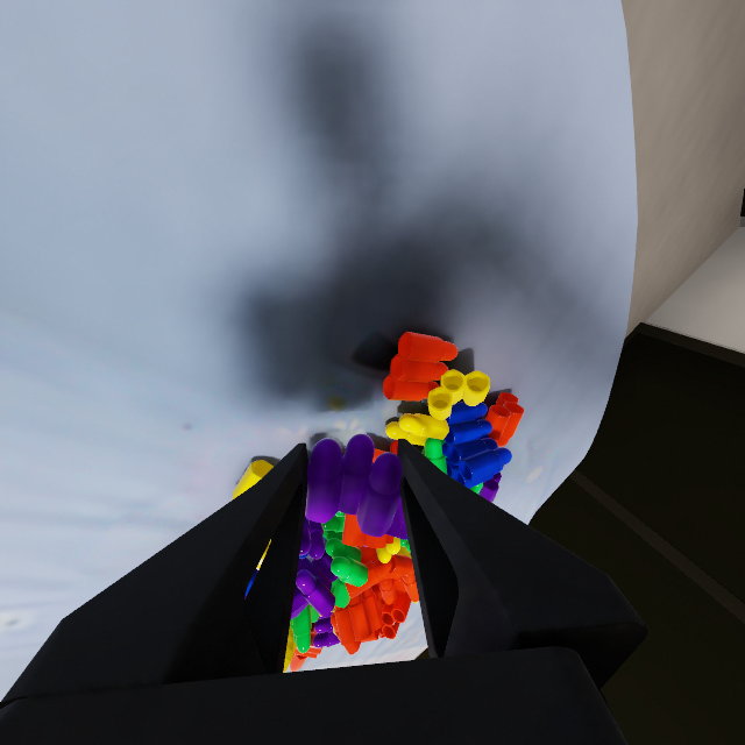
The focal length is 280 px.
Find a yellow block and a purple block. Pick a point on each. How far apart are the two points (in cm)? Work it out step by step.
Yellow block: pixel (413, 430), depth ≈ 18.3 cm
Purple block: pixel (335, 490), depth ≈ 11.3 cm
Offset across the image ≈ 4.3 cm
Depth offset = 18.3 − 11.3 = 7.0 cm
Total distance = √(offset across the image² + depth offset²) = √(4.3² + 7.0²) = 8.2 cm
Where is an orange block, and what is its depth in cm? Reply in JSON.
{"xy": [505, 425], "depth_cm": 21.3}
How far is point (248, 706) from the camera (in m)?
0.03
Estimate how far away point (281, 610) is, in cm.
7.9
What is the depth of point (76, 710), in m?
0.03
